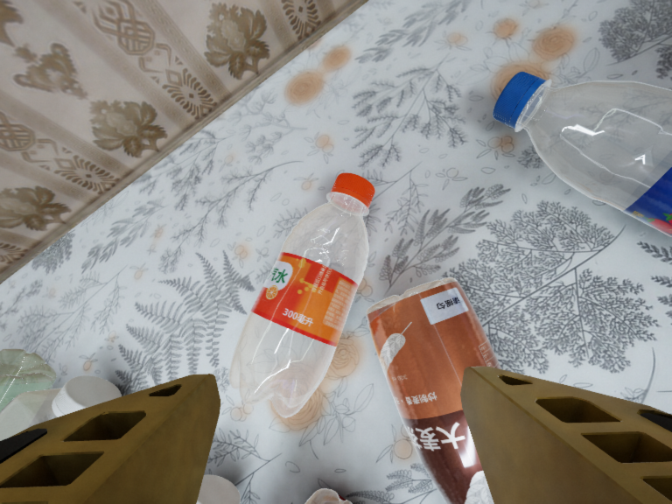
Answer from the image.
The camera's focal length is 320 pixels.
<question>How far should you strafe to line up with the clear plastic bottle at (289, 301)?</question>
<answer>Left by 28 millimetres</answer>
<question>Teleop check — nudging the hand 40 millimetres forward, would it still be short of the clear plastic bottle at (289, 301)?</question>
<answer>Yep</answer>
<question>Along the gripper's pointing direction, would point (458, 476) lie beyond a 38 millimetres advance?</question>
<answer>Nope</answer>
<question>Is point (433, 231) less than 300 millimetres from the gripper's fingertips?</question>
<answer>Yep</answer>
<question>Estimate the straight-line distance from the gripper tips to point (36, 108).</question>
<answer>357 millimetres</answer>
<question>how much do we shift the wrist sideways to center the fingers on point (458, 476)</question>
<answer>Right by 53 millimetres</answer>
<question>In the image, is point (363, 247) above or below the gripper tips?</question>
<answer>Above</answer>
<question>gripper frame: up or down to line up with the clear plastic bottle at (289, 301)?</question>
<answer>Down</answer>
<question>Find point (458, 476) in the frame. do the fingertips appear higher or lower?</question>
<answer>Higher</answer>
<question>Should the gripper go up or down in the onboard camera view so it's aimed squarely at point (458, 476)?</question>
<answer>Down</answer>
